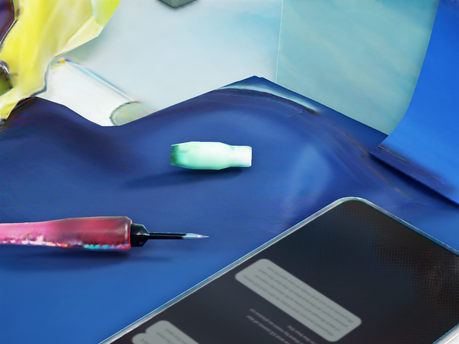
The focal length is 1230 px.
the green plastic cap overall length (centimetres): 3.1
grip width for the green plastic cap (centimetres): 1.1
